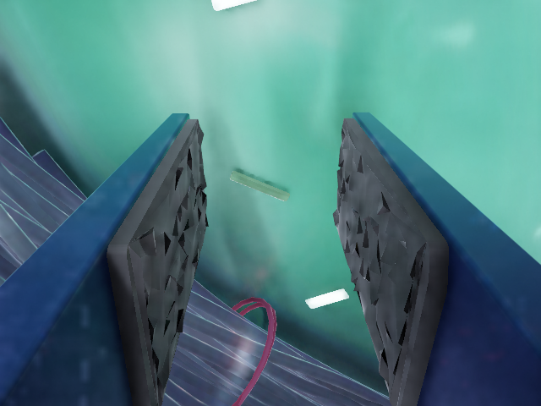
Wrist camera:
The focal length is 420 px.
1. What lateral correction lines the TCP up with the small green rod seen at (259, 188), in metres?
0.003m to the left
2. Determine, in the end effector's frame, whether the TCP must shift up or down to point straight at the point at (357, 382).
down
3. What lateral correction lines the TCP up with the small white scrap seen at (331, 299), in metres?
0.020m to the right
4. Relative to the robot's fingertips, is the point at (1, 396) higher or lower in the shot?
lower
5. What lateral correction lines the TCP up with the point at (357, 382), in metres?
0.029m to the right
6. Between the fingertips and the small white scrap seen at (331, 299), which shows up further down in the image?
the small white scrap seen at (331, 299)
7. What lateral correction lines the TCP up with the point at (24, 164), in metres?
0.061m to the left
